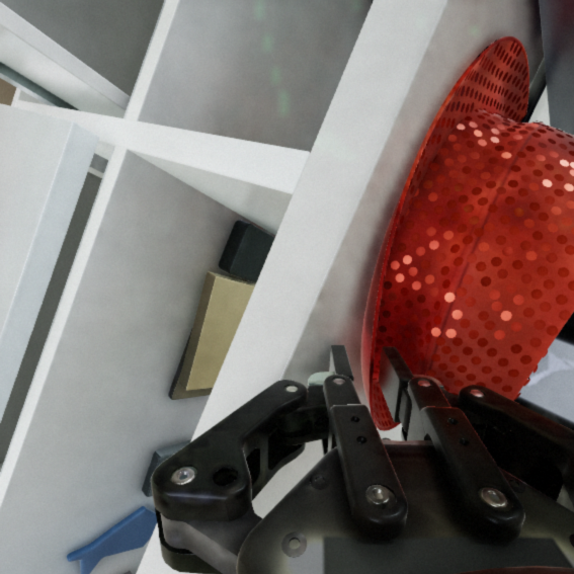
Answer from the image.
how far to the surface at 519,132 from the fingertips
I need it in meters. The surface at 519,132 is 0.152 m away.
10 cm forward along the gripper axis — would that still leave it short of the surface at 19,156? yes
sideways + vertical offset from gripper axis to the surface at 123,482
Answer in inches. It's 9.6 in to the left and 8.3 in down in the gripper's frame.
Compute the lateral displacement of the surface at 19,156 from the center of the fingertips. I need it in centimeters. Maybe 27.5 cm to the left.
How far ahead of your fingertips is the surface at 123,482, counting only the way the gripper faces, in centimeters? About 13.0 cm.
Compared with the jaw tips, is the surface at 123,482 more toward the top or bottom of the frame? The surface at 123,482 is closer to the bottom edge than the jaw tips.
